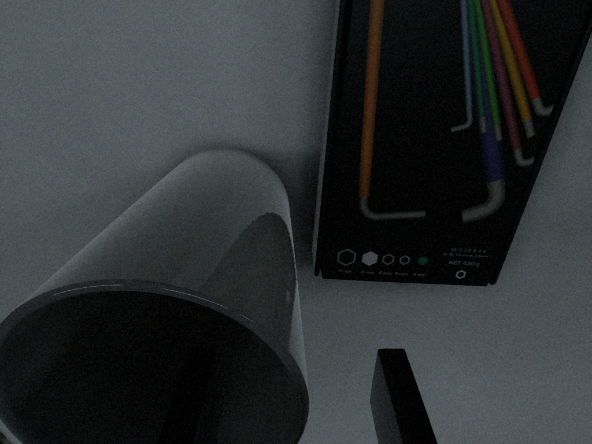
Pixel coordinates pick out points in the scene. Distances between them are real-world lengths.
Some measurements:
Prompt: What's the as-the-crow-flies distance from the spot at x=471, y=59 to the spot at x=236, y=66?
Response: 103 mm

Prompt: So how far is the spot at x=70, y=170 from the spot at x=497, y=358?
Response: 301 mm

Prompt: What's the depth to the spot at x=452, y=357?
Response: 267 mm

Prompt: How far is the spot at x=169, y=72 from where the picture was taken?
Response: 179 mm

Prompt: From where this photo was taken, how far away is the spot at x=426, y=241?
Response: 186 mm

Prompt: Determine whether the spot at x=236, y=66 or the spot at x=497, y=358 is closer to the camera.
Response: the spot at x=236, y=66

